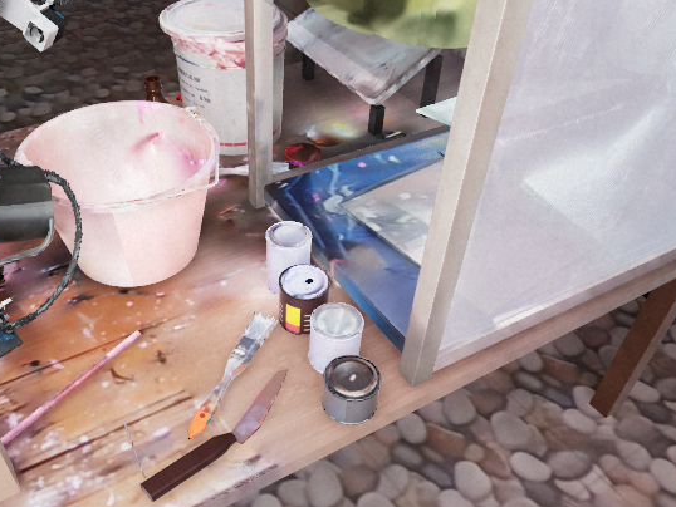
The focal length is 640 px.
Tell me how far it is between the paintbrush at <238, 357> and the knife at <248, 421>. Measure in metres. 0.084
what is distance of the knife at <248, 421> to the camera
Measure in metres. 0.656
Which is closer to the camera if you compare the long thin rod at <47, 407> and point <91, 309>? long thin rod at <47, 407>
